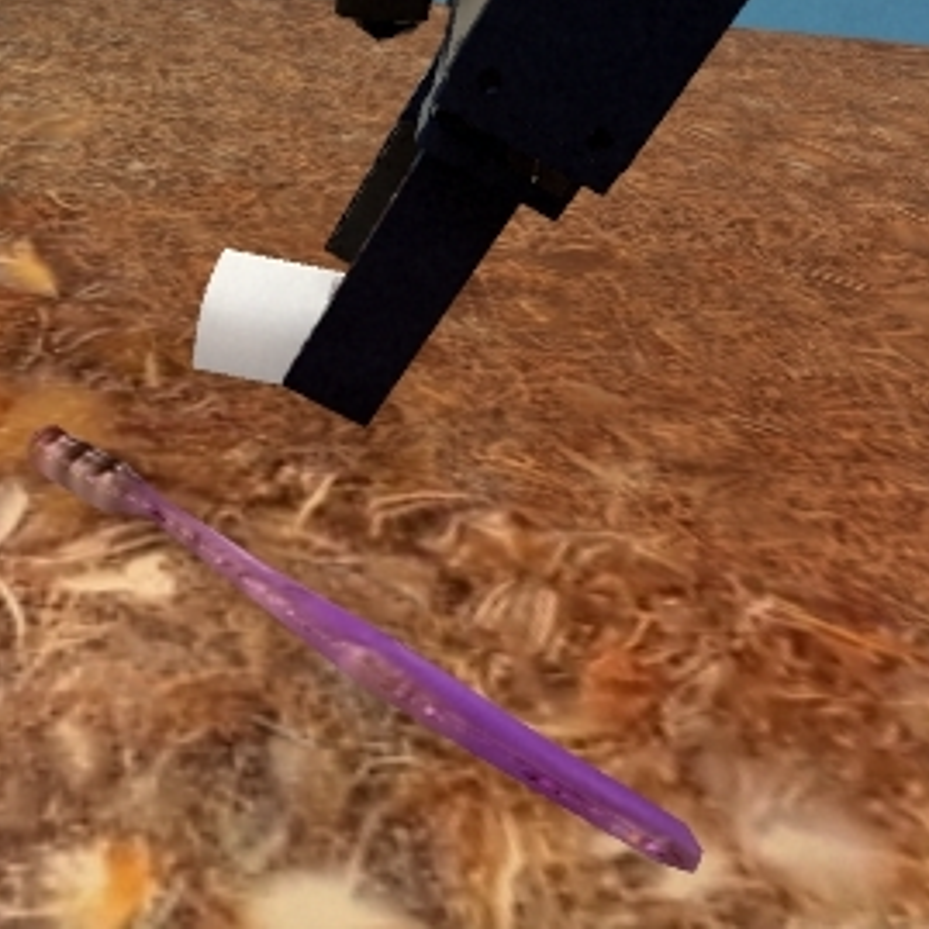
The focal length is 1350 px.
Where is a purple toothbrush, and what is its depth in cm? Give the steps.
Pixel: (533, 751)
Opposite edges: (28, 436), (697, 866)
Apparent size = sqrt((697 - 28)^2 + (866 - 436)^2) = 795 px
Physical size: about 18.2 cm
Depth = focal length * physical size / apparent size = 1350 * 18.2 / 795 = 30.9 cm
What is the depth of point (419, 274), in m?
0.342
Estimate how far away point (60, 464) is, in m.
0.335
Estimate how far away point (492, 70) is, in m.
0.279
